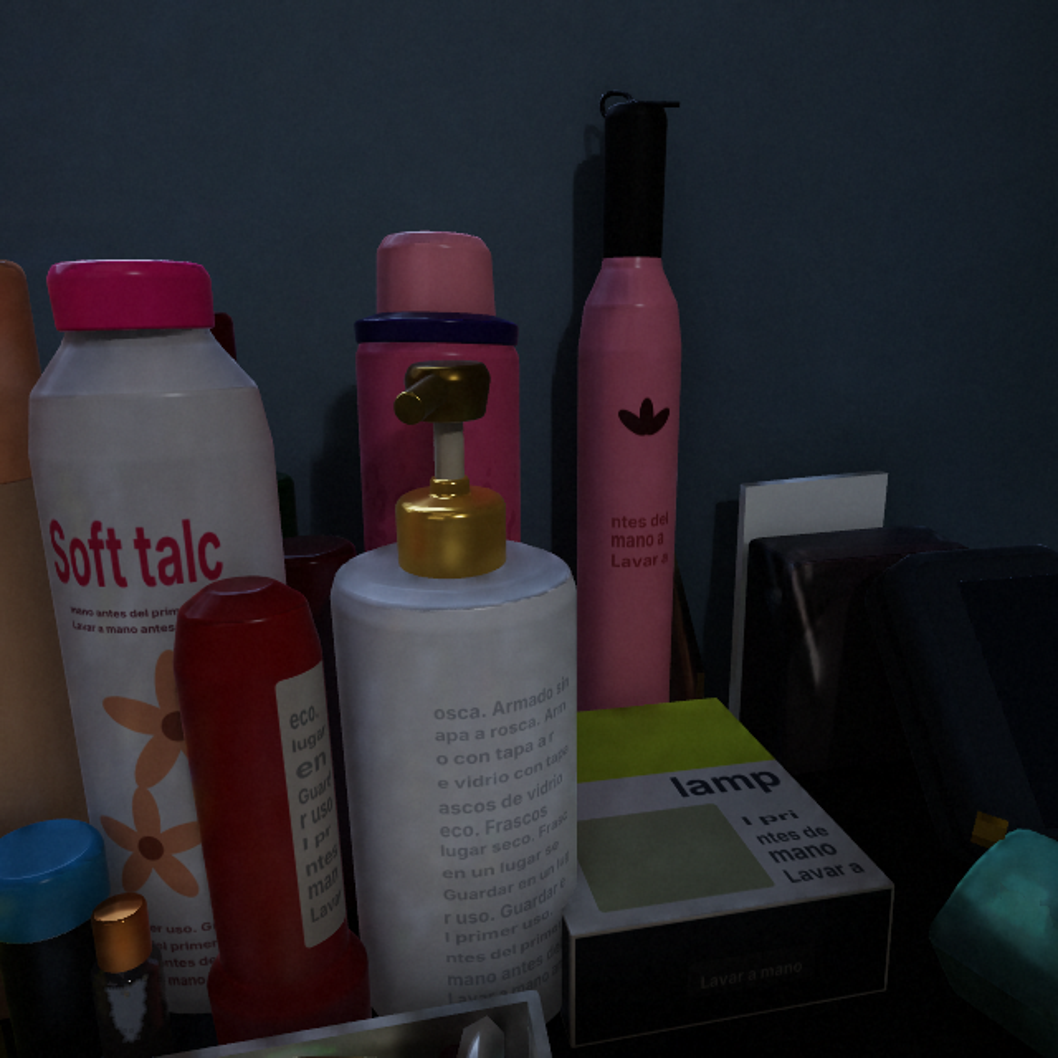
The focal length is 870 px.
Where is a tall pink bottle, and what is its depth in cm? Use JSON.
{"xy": [622, 557], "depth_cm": 42.6}
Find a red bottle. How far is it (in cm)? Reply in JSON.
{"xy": [262, 883], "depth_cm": 25.0}
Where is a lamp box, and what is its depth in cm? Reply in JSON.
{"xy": [705, 921], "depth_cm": 28.3}
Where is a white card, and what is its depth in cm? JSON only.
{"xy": [842, 511], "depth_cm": 47.6}
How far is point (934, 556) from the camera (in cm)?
40.0
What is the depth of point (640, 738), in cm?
39.8
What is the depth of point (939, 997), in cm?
30.4
